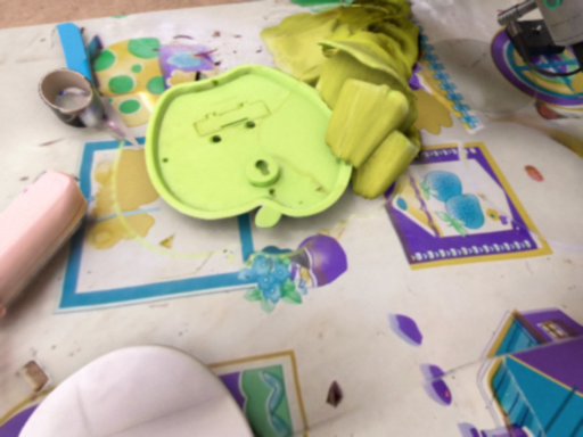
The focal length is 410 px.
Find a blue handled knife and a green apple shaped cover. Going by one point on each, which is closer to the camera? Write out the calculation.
Blue handled knife: at (79, 59), depth ~ 40.9 cm
Green apple shaped cover: at (202, 183), depth ~ 31.6 cm
Compare the depths: 31.6 < 40.9
Closer to the camera: green apple shaped cover
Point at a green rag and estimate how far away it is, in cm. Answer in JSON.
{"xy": [342, 65], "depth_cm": 33.7}
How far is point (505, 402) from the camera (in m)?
0.25
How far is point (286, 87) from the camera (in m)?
0.37
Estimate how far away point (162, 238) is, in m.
0.31
